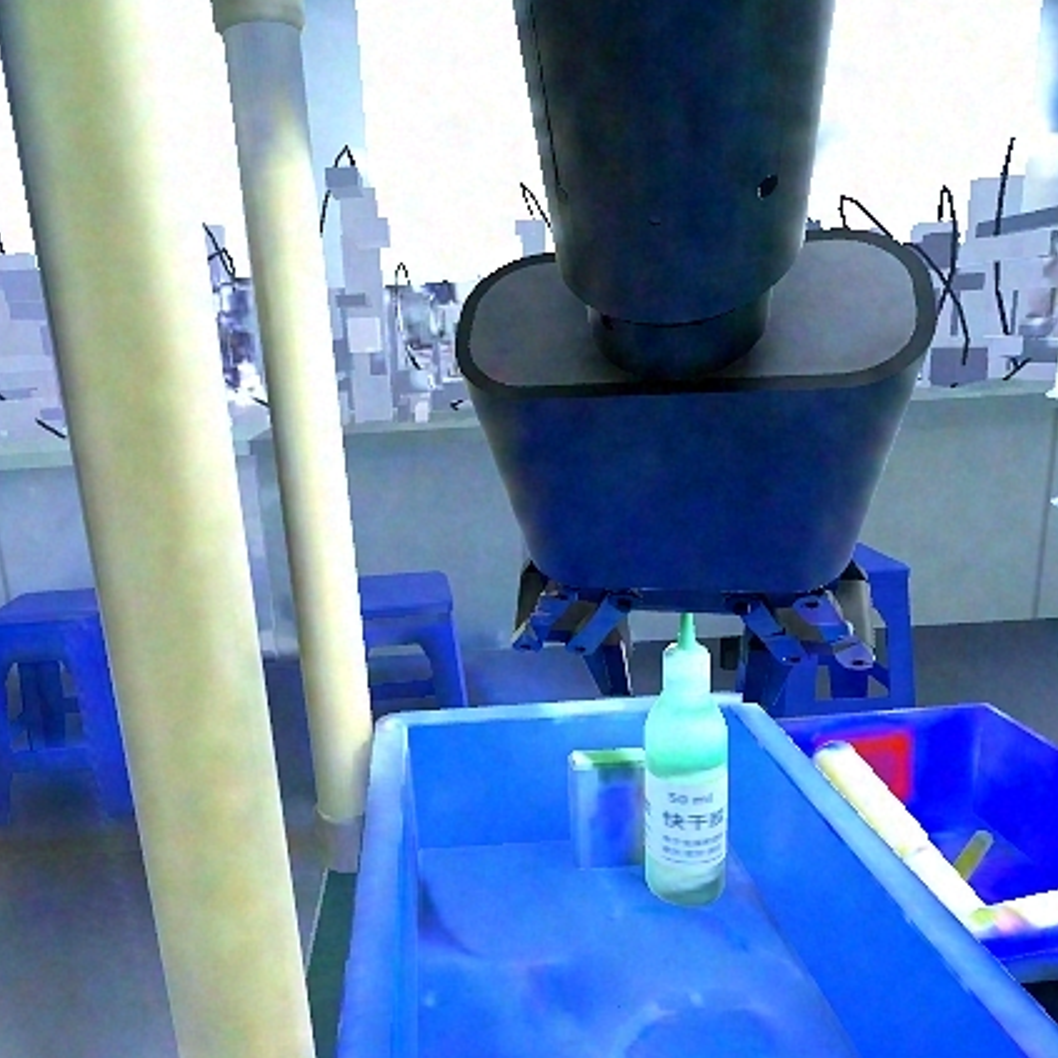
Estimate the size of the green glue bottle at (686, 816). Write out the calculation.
Real size ≈ 9.7 cm
Opposite edges: (686, 695), (686, 907)
Apparent size = 907 - 695 = 212 px
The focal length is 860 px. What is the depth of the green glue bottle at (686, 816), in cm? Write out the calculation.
Distance = focal length · real size / apparent size = 860 · 9.7 / 212 = 39.3 cm
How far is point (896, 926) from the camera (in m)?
0.268
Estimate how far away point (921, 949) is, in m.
0.255
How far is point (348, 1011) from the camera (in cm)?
23.8
